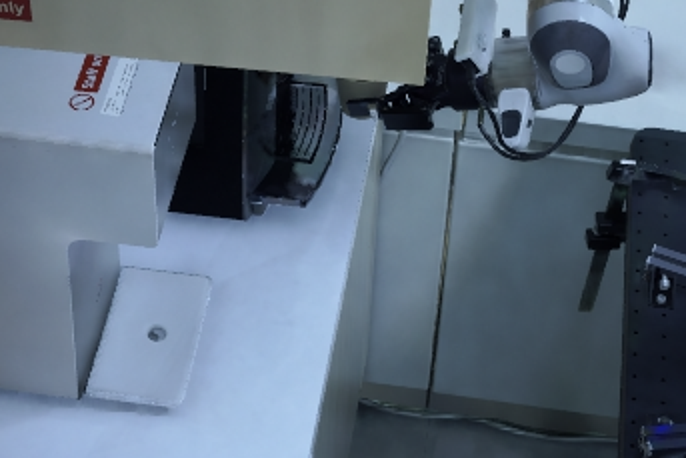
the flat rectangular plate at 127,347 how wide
about 0.3 ft
